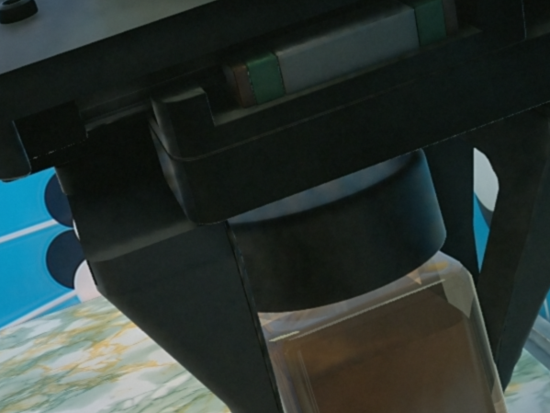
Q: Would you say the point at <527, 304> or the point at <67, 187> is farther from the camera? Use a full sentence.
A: Between the point at <527, 304> and the point at <67, 187>, the one lying at greater depth is the point at <527, 304>.
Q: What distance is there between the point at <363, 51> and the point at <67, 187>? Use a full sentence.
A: As the crow flies, the point at <363, 51> to the point at <67, 187> is 49 mm.
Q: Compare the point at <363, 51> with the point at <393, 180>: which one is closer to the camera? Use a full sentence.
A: In this photo, of the point at <363, 51> and the point at <393, 180>, the one closer to the camera is the point at <363, 51>.
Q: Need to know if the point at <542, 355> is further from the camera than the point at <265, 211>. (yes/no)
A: yes
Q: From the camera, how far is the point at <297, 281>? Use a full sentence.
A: By my estimate, the point at <297, 281> is 163 mm from the camera.
